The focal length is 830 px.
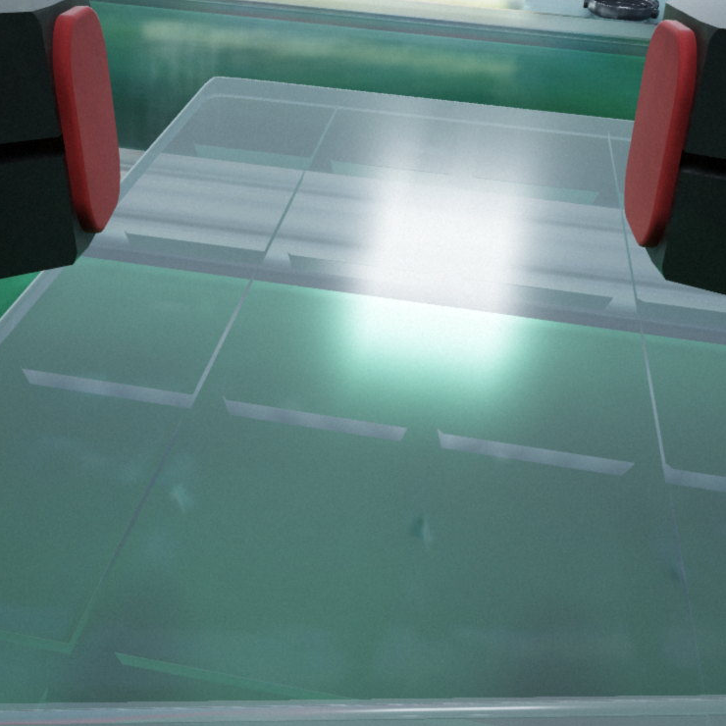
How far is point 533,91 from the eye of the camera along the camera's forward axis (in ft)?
1.428

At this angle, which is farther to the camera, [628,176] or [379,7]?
[379,7]

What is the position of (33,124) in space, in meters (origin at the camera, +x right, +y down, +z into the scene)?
(-0.048, -0.035, 0.122)

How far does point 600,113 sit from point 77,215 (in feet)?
1.117

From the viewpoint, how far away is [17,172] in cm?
12.4

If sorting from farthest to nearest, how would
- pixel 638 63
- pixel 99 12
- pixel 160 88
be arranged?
pixel 99 12, pixel 638 63, pixel 160 88

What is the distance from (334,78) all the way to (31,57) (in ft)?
1.104

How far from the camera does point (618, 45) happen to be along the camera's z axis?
49.3cm

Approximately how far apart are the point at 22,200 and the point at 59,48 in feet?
0.075

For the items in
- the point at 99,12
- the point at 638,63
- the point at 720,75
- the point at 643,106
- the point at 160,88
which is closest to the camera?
the point at 720,75

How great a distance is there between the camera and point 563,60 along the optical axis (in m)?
0.481

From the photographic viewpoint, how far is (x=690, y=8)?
0.138 m

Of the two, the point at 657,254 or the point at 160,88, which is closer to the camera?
the point at 657,254

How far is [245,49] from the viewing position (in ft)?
1.540

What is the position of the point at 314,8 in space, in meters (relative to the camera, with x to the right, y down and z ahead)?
(-0.030, -0.218, 0.513)

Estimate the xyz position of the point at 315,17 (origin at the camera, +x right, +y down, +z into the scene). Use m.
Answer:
(-0.029, -0.214, 0.515)

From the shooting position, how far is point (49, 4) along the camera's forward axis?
124mm

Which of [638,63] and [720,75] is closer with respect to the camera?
[720,75]

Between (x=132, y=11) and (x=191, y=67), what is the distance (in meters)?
0.114

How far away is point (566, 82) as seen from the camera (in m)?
0.449

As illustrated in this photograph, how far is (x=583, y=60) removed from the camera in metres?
0.483

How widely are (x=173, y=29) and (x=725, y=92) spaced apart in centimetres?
43.9

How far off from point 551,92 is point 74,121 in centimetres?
35.7
